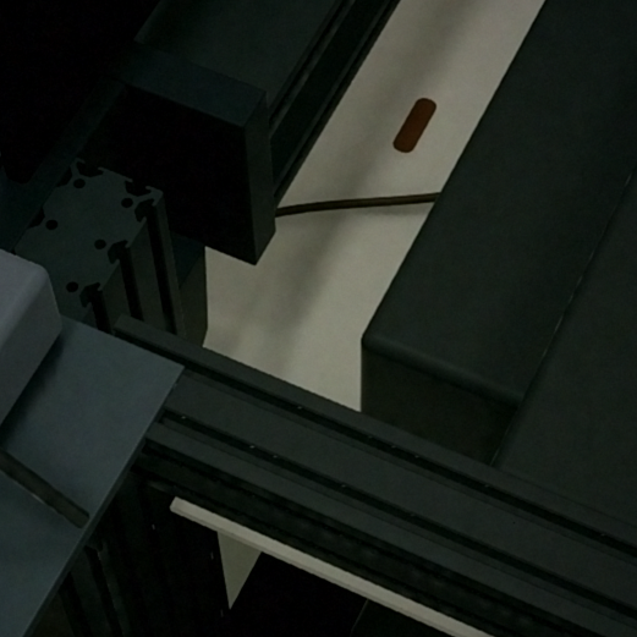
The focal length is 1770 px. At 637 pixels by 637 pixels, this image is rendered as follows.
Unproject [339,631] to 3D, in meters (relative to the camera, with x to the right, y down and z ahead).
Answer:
(0.014, 0.210, 1.185)

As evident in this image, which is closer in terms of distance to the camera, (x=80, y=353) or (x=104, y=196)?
(x=80, y=353)

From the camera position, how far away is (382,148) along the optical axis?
2.808 ft

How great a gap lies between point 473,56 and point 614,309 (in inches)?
9.63

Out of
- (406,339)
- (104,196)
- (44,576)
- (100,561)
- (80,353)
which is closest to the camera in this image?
(44,576)

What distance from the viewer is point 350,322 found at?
0.81 m

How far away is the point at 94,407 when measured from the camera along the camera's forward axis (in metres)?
0.59

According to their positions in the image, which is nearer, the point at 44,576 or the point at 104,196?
the point at 44,576

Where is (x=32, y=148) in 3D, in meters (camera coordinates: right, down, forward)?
(-0.104, -0.062, 0.641)

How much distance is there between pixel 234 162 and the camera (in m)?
0.68

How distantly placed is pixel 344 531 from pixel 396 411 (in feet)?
0.58

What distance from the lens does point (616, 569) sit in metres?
0.56

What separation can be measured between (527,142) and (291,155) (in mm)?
103

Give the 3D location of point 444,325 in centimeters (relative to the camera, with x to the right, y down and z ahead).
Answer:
(5.1, 0.3, 71.7)

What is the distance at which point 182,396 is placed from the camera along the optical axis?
596 mm

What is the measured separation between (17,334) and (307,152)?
0.23 m

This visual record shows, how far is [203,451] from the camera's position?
58.5 centimetres

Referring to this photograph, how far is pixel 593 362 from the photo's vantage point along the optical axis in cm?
66.7

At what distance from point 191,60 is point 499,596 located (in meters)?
0.27

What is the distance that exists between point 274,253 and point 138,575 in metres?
0.16

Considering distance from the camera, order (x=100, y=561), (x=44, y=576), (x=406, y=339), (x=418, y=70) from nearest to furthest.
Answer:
(x=44, y=576) → (x=406, y=339) → (x=100, y=561) → (x=418, y=70)

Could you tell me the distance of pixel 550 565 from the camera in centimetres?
56.2

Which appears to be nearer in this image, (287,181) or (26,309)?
(26,309)
